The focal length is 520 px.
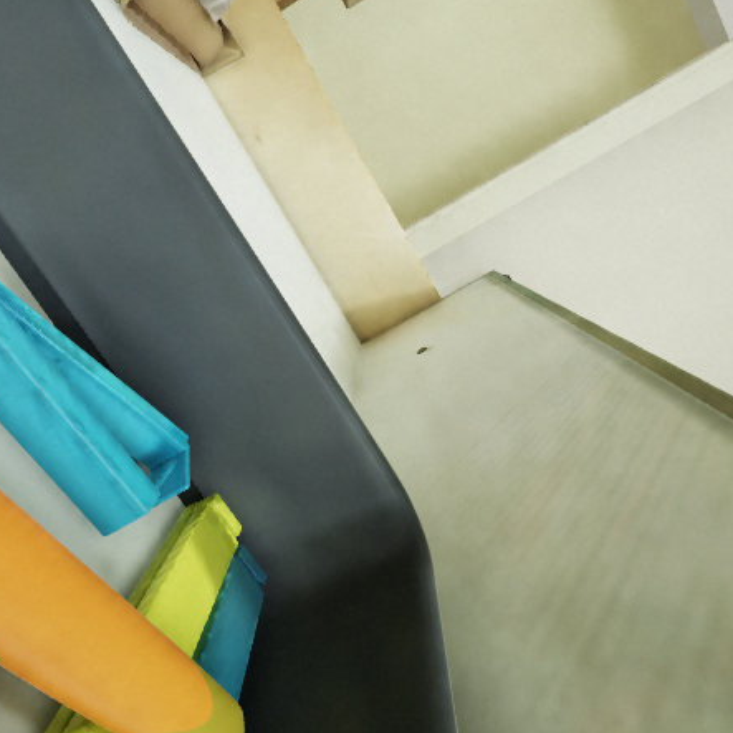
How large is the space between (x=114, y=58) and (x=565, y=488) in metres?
0.173

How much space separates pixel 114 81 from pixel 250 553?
117 millimetres

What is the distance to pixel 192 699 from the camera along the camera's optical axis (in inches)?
3.33

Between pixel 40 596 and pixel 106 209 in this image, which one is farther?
pixel 106 209

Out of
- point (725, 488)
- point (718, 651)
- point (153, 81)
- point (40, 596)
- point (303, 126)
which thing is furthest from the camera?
point (303, 126)

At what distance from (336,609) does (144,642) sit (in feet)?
0.165

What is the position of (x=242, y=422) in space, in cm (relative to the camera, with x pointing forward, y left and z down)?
(13.1, 3.1, 1.2)

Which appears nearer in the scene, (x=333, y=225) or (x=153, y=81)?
(x=153, y=81)

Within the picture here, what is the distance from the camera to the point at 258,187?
460 millimetres

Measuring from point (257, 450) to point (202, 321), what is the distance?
35mm

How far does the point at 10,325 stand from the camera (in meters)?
0.092

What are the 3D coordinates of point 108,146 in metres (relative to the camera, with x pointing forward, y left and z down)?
(0.115, 0.059, -0.051)

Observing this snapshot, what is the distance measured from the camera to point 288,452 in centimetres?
13.5

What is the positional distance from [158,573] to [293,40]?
49.5 cm

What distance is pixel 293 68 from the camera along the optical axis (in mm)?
464

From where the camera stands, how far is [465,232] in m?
1.728

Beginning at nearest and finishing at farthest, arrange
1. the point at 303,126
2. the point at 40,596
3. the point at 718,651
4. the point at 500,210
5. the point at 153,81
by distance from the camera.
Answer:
the point at 40,596, the point at 718,651, the point at 153,81, the point at 303,126, the point at 500,210

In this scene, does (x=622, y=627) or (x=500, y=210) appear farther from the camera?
(x=500, y=210)

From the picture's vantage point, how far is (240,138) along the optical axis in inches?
19.10

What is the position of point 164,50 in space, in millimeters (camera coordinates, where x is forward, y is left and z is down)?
(388, 160, -254)

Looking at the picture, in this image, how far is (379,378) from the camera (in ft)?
1.305

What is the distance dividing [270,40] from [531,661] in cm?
51.6

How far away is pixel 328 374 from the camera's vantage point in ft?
0.440
